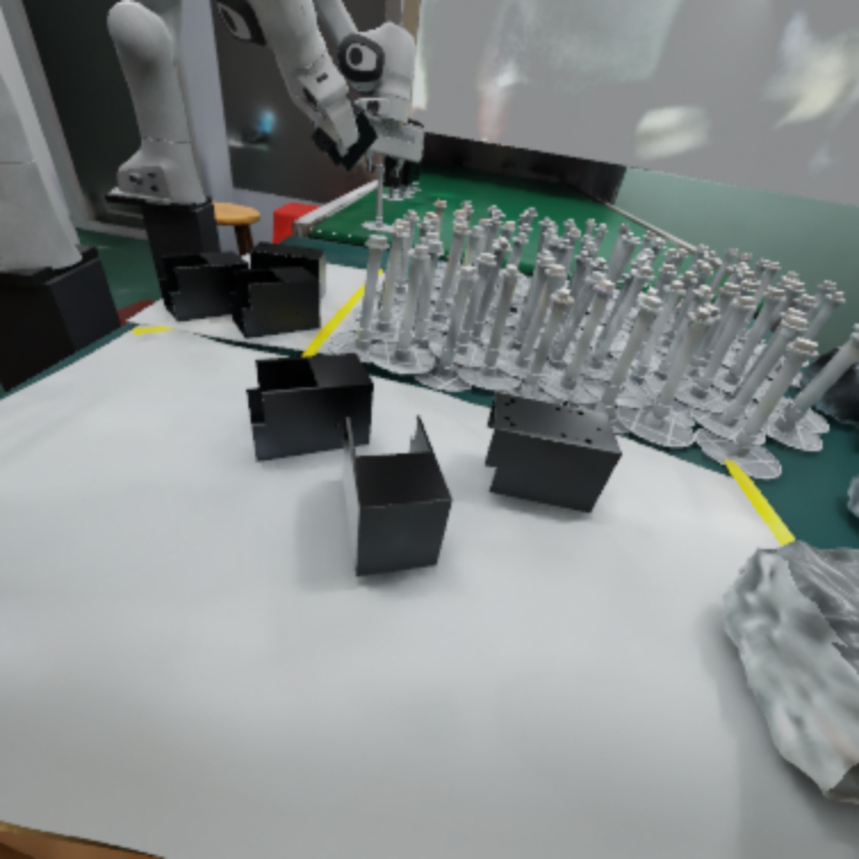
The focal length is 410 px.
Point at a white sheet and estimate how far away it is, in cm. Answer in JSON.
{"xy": [336, 290], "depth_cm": 76.5}
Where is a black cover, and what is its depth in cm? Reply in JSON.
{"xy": [402, 509], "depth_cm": 26.6}
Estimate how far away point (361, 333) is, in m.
0.568
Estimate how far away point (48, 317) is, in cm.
64.8
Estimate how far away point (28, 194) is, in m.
0.594
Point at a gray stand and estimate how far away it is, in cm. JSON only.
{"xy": [418, 363], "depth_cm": 56.4}
